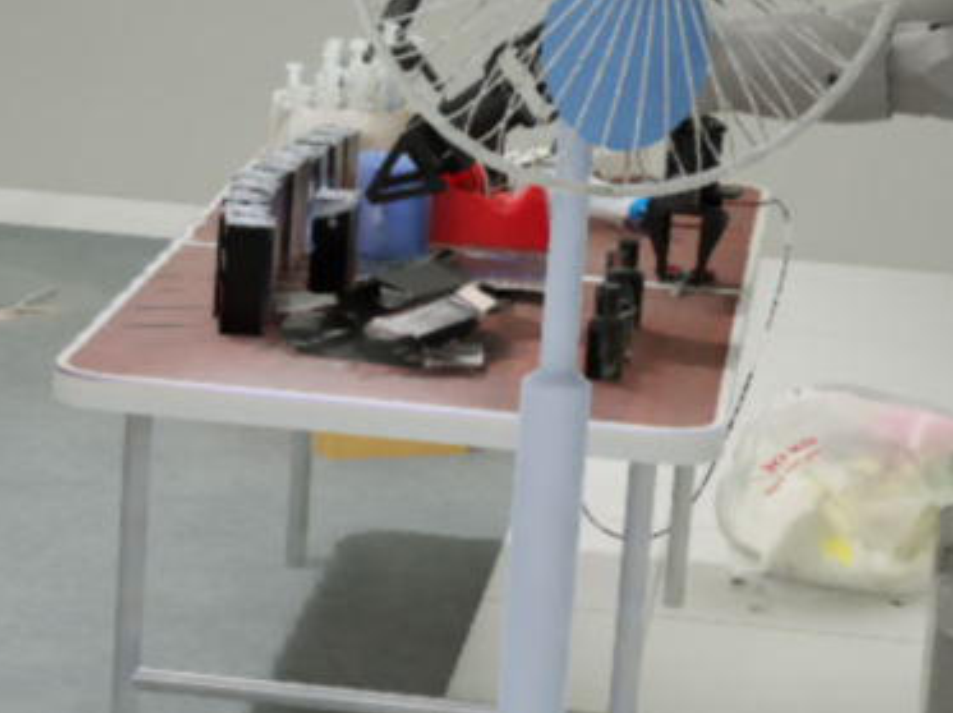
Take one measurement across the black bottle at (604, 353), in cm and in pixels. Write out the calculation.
Actual size: about 5.8 cm
Opposite edges: (603, 380), (607, 317)
Size in pixels = sqrt((607 - 603)^2 + (380 - 317)^2) = 63 px
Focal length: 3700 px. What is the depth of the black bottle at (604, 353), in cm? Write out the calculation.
Depth = focal length * actual size / size in pixels = 3700 * 5.8 / 63 = 340.6 cm
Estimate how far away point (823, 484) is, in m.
4.504
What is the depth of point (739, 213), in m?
4.166
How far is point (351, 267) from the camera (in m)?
3.558
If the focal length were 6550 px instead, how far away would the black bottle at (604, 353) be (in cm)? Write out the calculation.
Depth = focal length * actual size / size in pixels = 6550 * 5.8 / 63 = 603.0 cm
